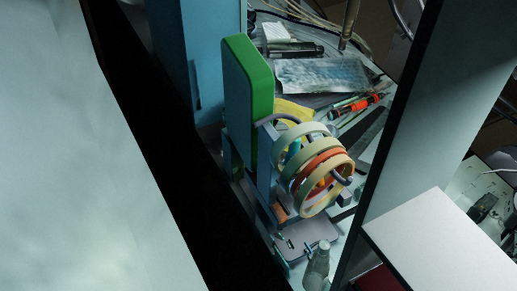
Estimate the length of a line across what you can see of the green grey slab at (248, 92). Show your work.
Real size ≈ 16.6 cm
Edge pixels: (245, 33), (254, 171)
Apparent size = sqrt((254 - 245)^2 + (171 - 33)^2) = 138 px
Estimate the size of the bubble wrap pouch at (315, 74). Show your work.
Real size ≈ 16.4 cm
Edge pixels: (276, 75), (368, 74)
Apparent size = sqrt((368 - 276)^2 + (75 - 74)^2) = 92 px
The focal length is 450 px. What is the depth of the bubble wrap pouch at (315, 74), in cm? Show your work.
Distance from the camera = focal length * real size / apparent size = 450 * 16.4 / 92 = 80.2 cm
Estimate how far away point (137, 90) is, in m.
1.188
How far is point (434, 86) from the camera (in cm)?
24.4
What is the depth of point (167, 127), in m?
0.970
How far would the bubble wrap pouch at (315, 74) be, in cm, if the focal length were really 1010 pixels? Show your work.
Distance from the camera = focal length * real size / apparent size = 1010 * 16.4 / 92 = 180.0 cm
